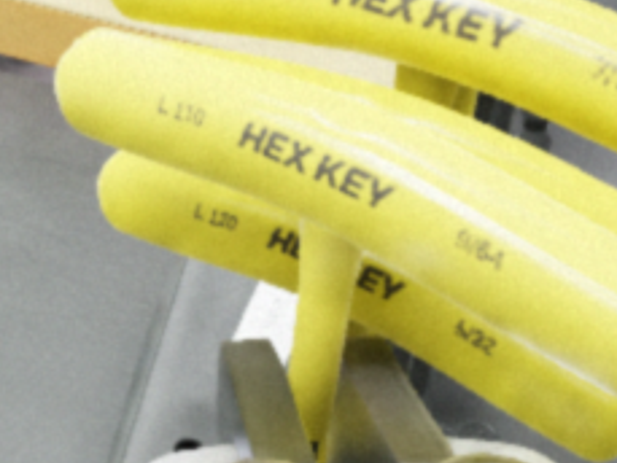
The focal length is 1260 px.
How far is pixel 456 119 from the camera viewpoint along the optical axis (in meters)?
0.164

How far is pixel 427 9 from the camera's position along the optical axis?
0.169 m

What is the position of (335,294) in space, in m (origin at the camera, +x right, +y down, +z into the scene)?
(0.003, 0.007, 0.146)

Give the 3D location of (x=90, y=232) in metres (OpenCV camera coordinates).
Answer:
(-0.065, 0.000, 0.374)

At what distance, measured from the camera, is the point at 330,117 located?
5.31 inches

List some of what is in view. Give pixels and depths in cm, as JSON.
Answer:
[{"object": "yellow wrench", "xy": [596, 300], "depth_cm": 12.1}]

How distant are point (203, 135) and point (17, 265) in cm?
23.0

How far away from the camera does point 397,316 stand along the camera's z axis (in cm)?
15.8

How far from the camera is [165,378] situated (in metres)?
0.273

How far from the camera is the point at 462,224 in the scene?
0.126m

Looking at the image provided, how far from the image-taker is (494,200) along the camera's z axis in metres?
0.127

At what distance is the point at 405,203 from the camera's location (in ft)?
0.422
